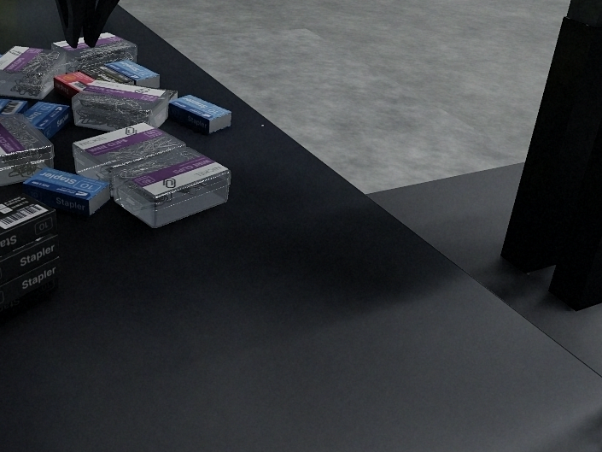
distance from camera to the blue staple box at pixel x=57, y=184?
50.8 centimetres.
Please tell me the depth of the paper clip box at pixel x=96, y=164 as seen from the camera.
52.3 centimetres.
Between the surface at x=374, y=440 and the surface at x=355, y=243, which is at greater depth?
The surface at x=355, y=243.
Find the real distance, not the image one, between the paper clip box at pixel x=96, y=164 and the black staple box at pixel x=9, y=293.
15.1 centimetres.
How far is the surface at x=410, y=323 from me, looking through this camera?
43.6 centimetres.
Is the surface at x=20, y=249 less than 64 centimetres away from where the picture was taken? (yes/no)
Yes.
